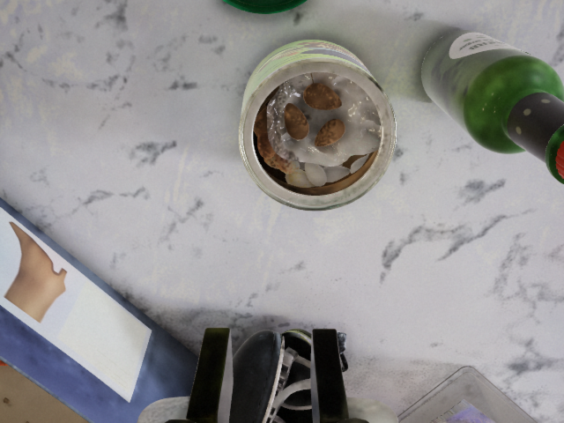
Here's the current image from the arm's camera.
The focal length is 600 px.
(1) How far is the almond at 318,97 beyond where the jaws currently end, along the gripper axis?
Solution: About 18.9 centimetres
(2) gap between jaw tips and the green bottle at 493,106?
Solution: About 17.0 centimetres
(3) Along the tool's pointing axis, how far past the tip is the nut tin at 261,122?
Solution: About 19.3 centimetres
(4) How far vertically does the almond at 318,97 sit from the gripper's forward line, in the gripper's own frame?
Solution: Up 3.1 centimetres
(5) Which direction, left or right, aligns the end effector with the almond at 318,97?
Solution: Right
(6) How far must I translate sideways so my jaws align with point 402,55?
Solution: Right 7.8 centimetres
(7) Calculate the end-effector-frame translation, excluding approach, that aligns the gripper with the nut tin.
Solution: Left 0.9 centimetres, up 1.6 centimetres
(8) To point my fingers straight at point 402,55, up or down in my image?
Solution: Up
